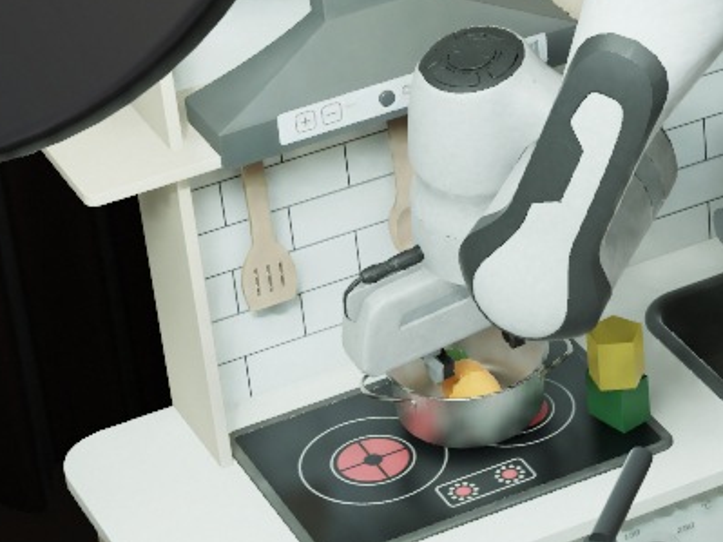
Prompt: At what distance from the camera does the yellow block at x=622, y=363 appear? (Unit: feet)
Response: 7.4 feet

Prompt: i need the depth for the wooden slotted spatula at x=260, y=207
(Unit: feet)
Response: 7.5 feet

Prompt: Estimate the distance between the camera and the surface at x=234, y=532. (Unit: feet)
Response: 7.4 feet

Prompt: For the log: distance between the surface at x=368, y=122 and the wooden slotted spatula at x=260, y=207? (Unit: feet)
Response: 0.4 feet

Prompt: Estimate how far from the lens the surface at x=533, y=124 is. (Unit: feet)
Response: 6.8 feet

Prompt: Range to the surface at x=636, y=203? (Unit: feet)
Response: 6.8 feet

